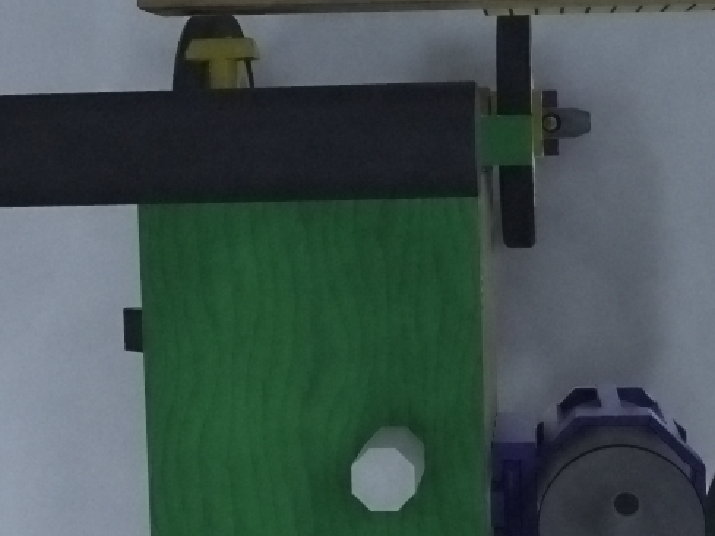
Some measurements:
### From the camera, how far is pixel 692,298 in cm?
Around 47.8 cm.

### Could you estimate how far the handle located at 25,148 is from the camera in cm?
The camera is 21.8 cm from the handle located at 25,148.

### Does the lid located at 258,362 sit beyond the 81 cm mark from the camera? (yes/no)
no

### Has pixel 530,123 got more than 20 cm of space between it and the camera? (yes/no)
yes

